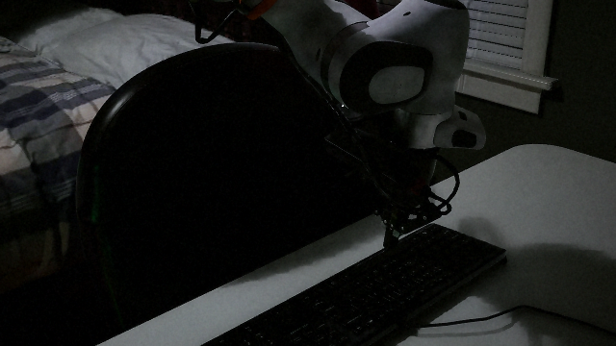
Q: Work out how far the point at (166,18) is from the camera's viewpoint. (Unit: meters) Leave out the unit.
A: 2.28
Q: how far away is the point at (450,31) from the camera in this shot
(Unit: meters) Leave out the unit.
A: 0.73
Q: In this picture, how far from the camera is the point at (6,202), in meters? Leave out the unit.
A: 1.51
Q: Farther one, the point at (366,279) or the point at (105,78)?
A: point at (105,78)
Q: is the point at (10,271) more distant from the lens than the point at (90,324)
Write 1 for yes and 0 for no.
A: 0
Q: From the point at (366,279), how far is the point at (90,324), in meters? Leave out the unit.
A: 1.40
